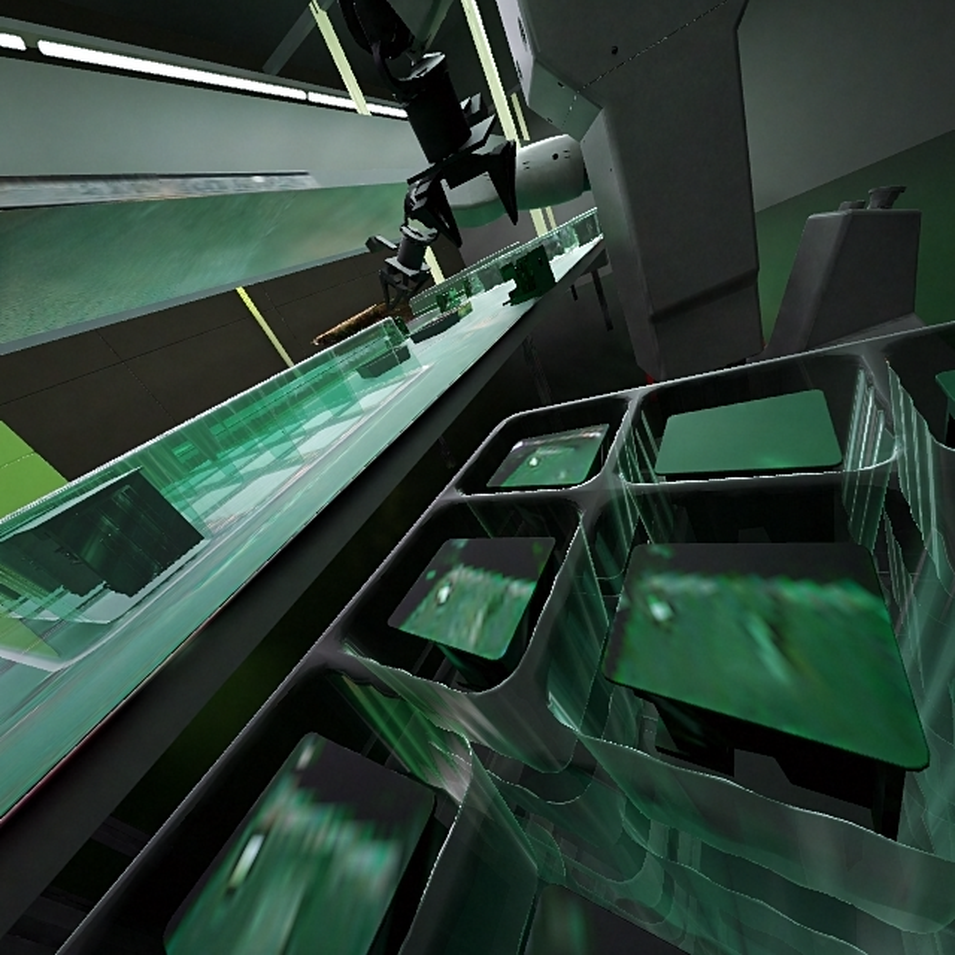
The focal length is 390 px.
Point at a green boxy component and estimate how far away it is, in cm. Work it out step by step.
Position in the image: (525, 270)
Edge pixels: (520, 257), (534, 296)
Span in the image = sqrt((534 - 520)**2 + (296 - 257)**2) = 41 px
Real span ~ 5.6 cm
Distance from the camera = focal length * real span / span in the image = 390 * 5.6 / 41 = 53.3 cm
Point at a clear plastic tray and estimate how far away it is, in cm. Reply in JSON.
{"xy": [158, 534], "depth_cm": 21.1}
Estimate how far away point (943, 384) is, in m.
0.136
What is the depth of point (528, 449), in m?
0.233
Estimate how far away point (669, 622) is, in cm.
10.7
